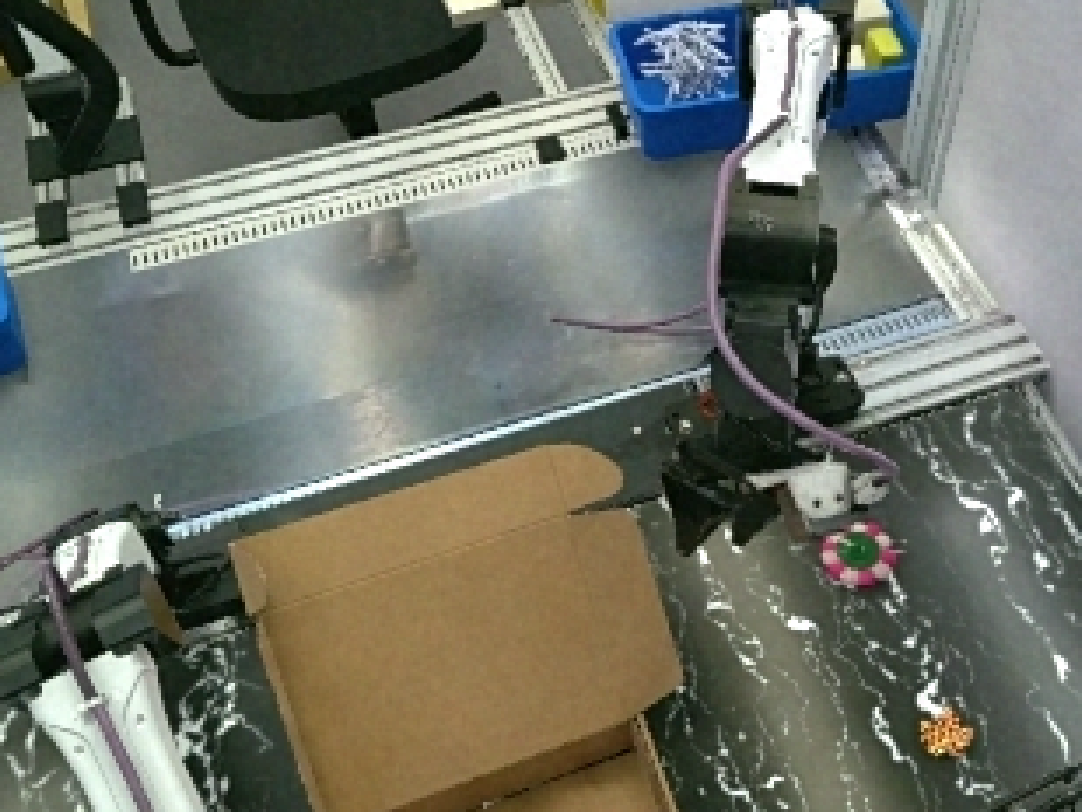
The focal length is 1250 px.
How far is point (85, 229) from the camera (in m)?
1.446
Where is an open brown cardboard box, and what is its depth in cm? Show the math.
Position in the image: (460, 666)
Opposite edges: (311, 808), (643, 717)
Size in pixels = √((643 − 311)² + (808 − 717)²) = 344 px
Real size ≈ 26.4 cm
Distance from the camera = focal length × real size / size in pixels = 1250 × 26.4 / 344 = 95.9 cm
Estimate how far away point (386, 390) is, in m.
1.312
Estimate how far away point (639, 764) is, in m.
1.078
